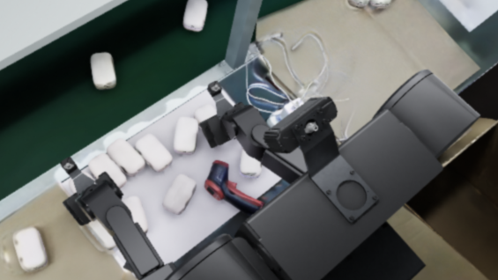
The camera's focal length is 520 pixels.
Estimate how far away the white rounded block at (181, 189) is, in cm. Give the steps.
Physical span ≈ 9.3 cm
Opposite edges: (170, 210), (188, 177)
Span in the image = √((188 - 170)² + (210 - 177)²) = 38 px
Depth = focal length × physical span / span in the image = 520 × 9.3 / 38 = 127.3 cm
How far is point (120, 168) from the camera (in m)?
1.260
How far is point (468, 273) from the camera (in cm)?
138.5
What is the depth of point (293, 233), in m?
0.631
